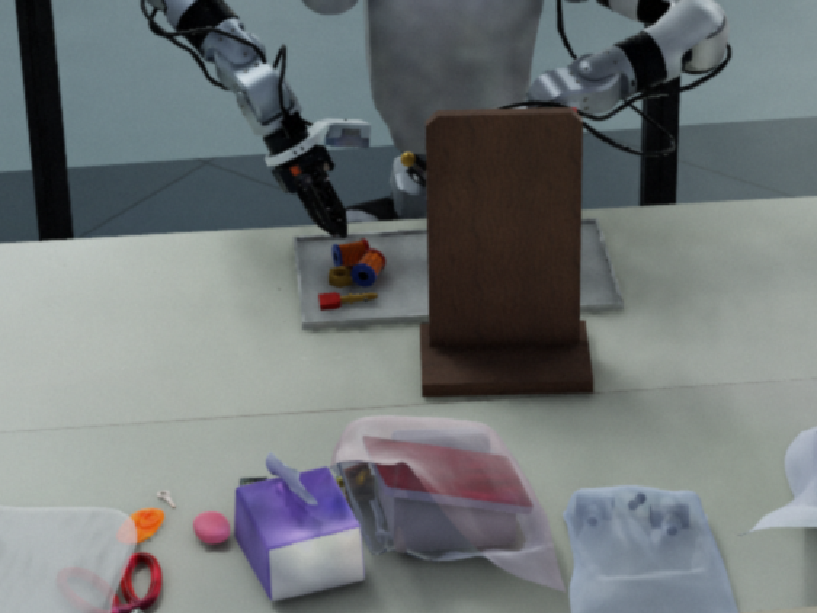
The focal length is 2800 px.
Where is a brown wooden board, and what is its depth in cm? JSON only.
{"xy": [505, 188], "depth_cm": 293.7}
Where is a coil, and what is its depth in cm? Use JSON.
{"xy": [355, 250], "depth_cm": 320.0}
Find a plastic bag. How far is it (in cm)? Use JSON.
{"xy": [31, 612], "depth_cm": 265.7}
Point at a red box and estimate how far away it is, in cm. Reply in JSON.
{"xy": [407, 506], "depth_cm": 270.2}
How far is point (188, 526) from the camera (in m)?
2.791
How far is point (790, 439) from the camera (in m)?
2.903
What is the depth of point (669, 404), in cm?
296.4
